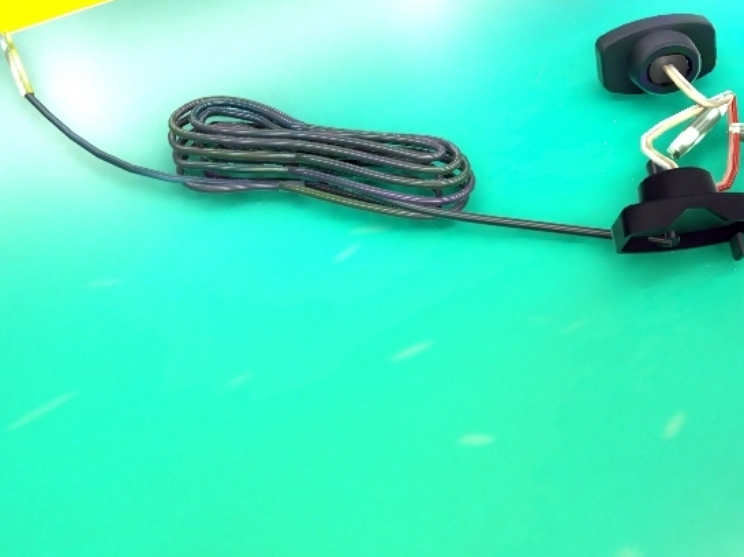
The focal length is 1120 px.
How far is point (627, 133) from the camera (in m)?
0.47
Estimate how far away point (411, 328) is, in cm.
40.9
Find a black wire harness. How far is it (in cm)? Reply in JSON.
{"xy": [346, 156], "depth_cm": 44.6}
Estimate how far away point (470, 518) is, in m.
0.36
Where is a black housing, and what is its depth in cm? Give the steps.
Position in the image: (687, 30)
Edge pixels: (595, 54), (716, 54)
Size in the image = 716 - 595 = 121 px
Real size: about 5.3 cm
Depth = focal length * real size / size in the image = 1120 * 5.3 / 121 = 49.1 cm
